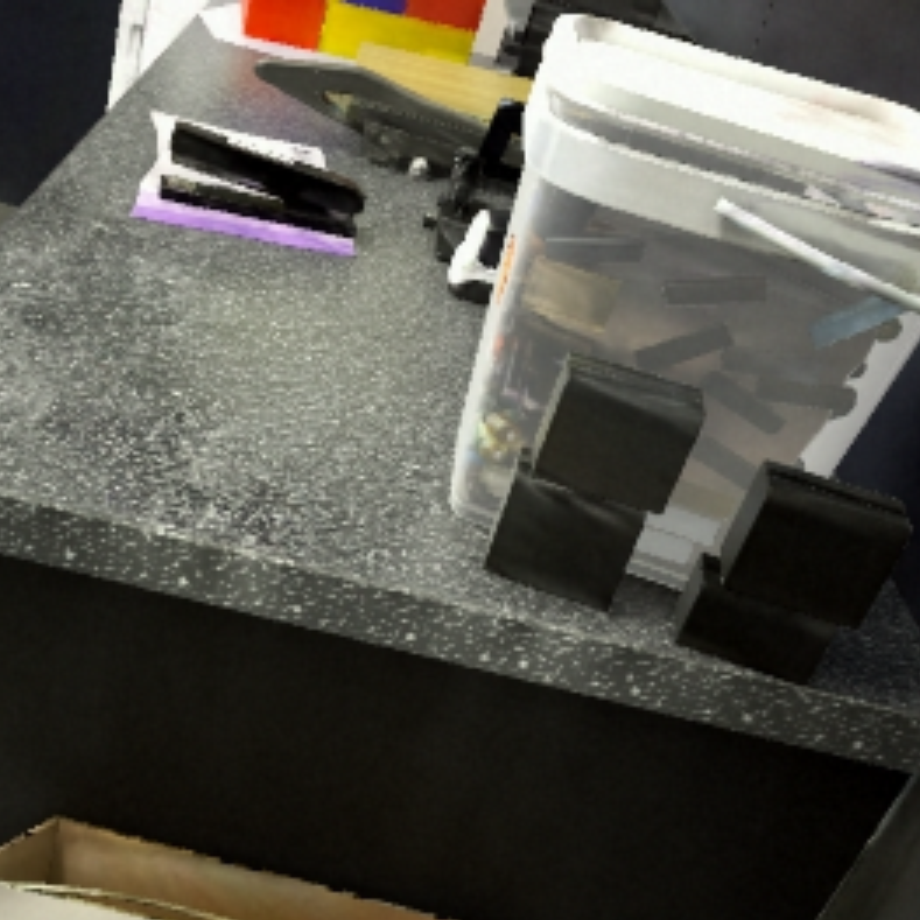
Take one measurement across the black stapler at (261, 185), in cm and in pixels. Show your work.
Physical size ~ 15.9 cm
Edges: (171, 159), (358, 213)
Size in pixels = sqrt((358 - 171)**2 + (213 - 159)**2) = 195 px
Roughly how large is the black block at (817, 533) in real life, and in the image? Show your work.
Physical size ~ 6.7 cm
Edges: (794, 608), (835, 479)
Size in pixels = sqrt((835 - 794)**2 + (608 - 479)**2) = 135 px
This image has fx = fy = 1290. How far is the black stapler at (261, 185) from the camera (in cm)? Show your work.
Distance from the camera = focal length * physical size / size in pixels = 1290 * 15.9 / 195 = 105.2 cm
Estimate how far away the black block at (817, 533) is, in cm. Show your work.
Distance from the camera = focal length * physical size / size in pixels = 1290 * 6.7 / 135 = 64.0 cm
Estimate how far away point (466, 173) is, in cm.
112.8
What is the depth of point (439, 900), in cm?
79.6
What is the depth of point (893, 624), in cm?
73.7
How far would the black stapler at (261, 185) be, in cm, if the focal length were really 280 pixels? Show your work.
Distance from the camera = focal length * physical size / size in pixels = 280 * 15.9 / 195 = 22.8 cm
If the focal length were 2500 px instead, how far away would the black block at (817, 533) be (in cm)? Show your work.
Distance from the camera = focal length * physical size / size in pixels = 2500 * 6.7 / 135 = 124.1 cm
